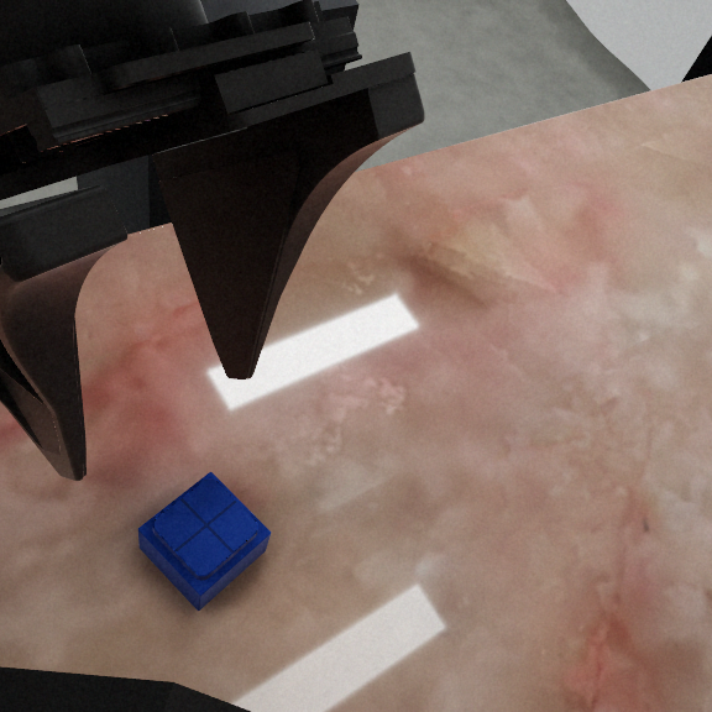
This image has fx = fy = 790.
The blue toy brick at (200, 565) is approximately 4 cm in width.
From the look of it, the blue toy brick at (200, 565) is 26 cm from the camera.
